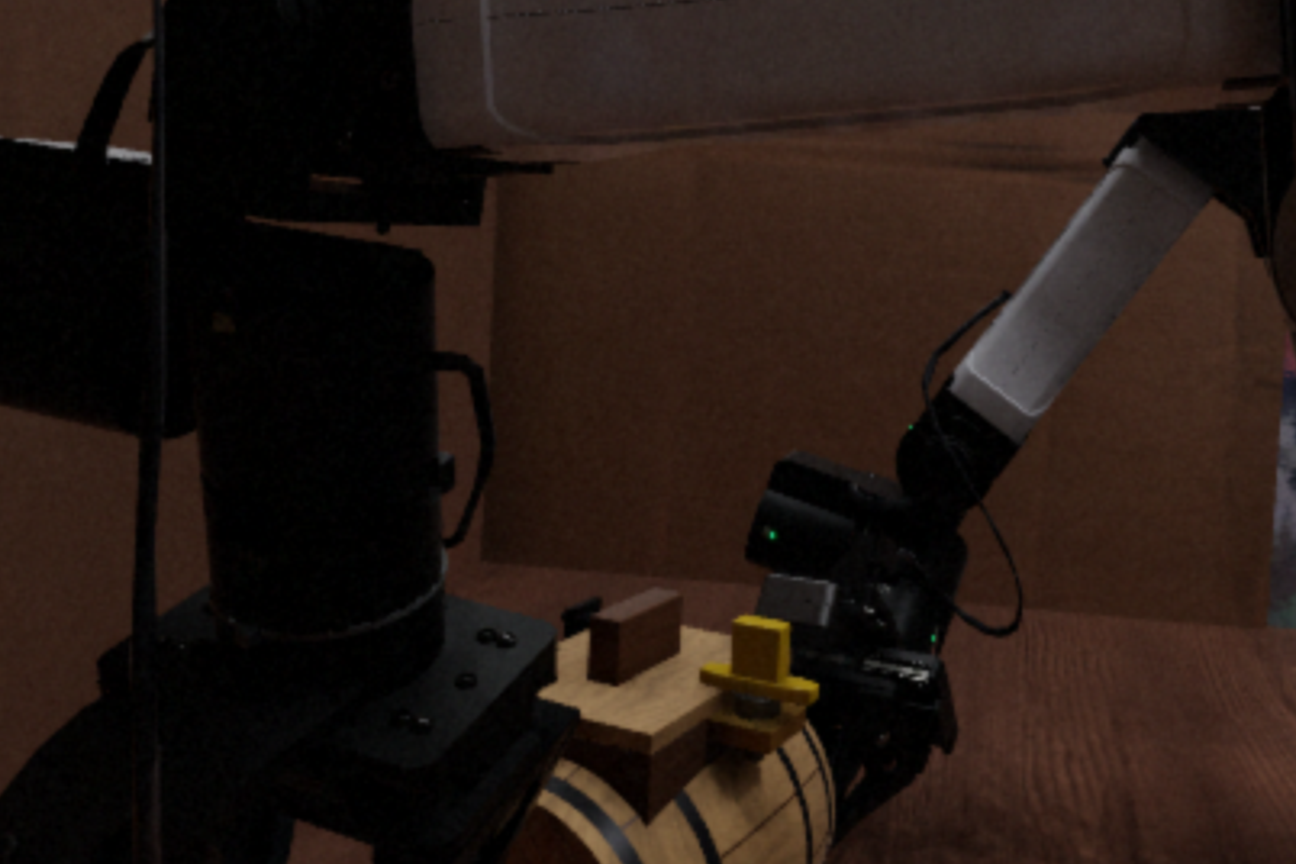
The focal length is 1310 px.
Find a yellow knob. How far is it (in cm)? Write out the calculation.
Location: (752, 662)
Edges: (731, 625), (775, 718)
Span in the image = √((775 − 731)² + (718 − 625)²) = 103 px
Actual span ≈ 3.7 cm
Depth = focal length × actual span ÷ span in the image = 1310 × 3.7 ÷ 103 = 47.1 cm
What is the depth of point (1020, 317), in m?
0.744
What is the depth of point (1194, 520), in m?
1.270
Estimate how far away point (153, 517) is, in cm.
21.3
